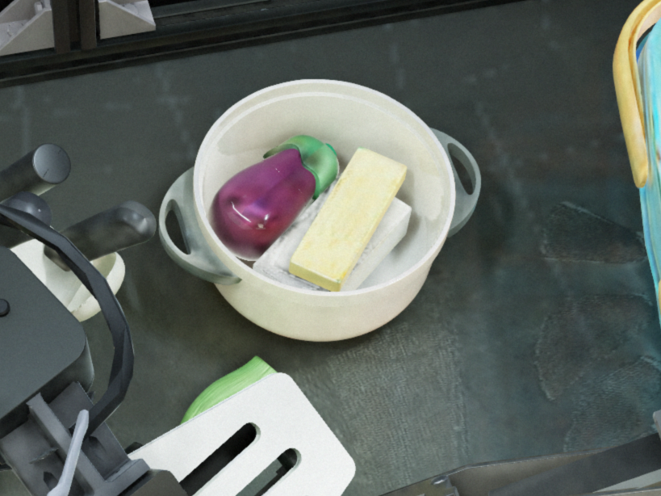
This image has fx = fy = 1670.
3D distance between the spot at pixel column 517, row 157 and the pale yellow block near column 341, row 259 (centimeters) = 13.3
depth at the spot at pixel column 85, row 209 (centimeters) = 78.4
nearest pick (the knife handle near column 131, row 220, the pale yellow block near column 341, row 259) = knife handle
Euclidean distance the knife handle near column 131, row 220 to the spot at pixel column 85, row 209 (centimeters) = 19.1
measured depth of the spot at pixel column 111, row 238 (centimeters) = 60.8
